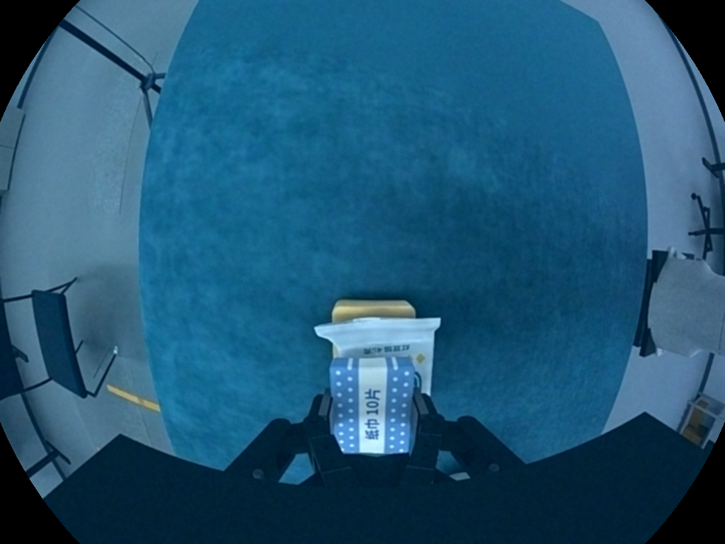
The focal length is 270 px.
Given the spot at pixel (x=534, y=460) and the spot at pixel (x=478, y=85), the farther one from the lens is the spot at pixel (x=534, y=460).
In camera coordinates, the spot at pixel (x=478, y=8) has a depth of 21.2 cm.
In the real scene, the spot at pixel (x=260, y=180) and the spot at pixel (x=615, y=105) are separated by 50.8 cm, point to point.
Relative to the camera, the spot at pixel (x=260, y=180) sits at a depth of 23.4 cm.
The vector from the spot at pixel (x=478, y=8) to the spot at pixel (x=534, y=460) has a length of 63.2 cm.
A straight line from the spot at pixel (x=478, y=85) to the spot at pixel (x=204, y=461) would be 57.9 cm long.
